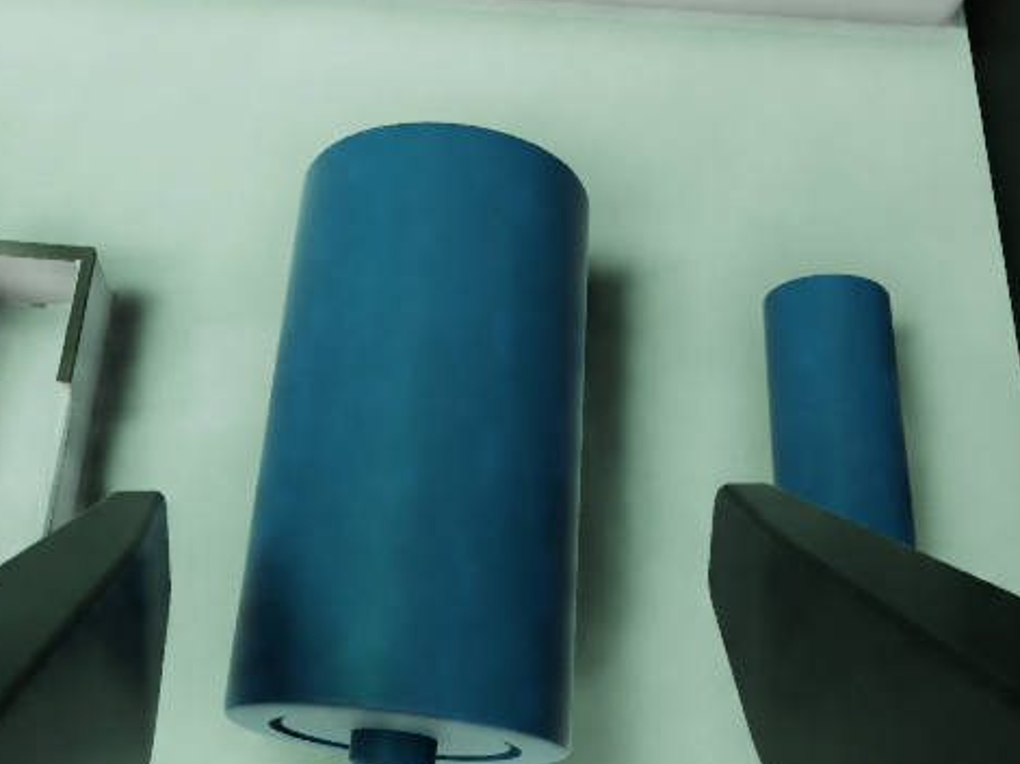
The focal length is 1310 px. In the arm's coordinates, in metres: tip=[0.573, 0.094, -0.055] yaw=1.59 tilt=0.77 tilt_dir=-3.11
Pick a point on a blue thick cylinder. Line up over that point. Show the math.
Blue thick cylinder: at (481, 269)
Spot straight below the gripper: (437, 559)
Error right in the picture ≈ 0.006 m
Error up in the picture ≈ 0.028 m
Picture right, in the arm's axes = (cos(yaw), sin(yaw)) = (cos(1.59), sin(1.59)) = (-0.019, 1.000)
Picture up, in the arm's axes = (-sin(yaw), cos(yaw)) = (-1.000, -0.019)
Move = error right × picture right + error up × picture up = 0.006 × (-0.019, 1.000) + 0.028 × (-1.000, -0.019) = (-0.028, 0.005) m
New position = tip + move = (0.573, 0.094) + (-0.028, 0.005) = (0.545, 0.099) m
Length of the move = √((-0.028)² + 0.005²) = 0.028 m
Lined up before moving (within 0.02 m)? 0.028 ≥ 0.02, so no
